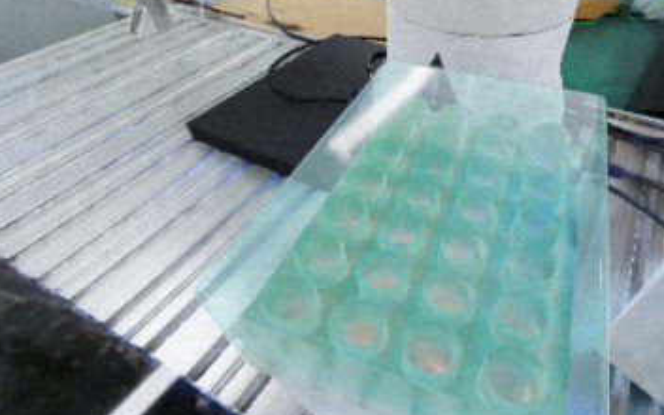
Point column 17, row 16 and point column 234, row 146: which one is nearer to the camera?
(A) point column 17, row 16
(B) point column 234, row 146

(B) point column 234, row 146

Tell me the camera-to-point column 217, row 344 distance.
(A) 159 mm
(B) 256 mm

(B) 256 mm

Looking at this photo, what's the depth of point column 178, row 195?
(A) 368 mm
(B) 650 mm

(A) 368 mm

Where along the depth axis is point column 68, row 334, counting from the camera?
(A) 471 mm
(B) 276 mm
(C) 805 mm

(B) 276 mm

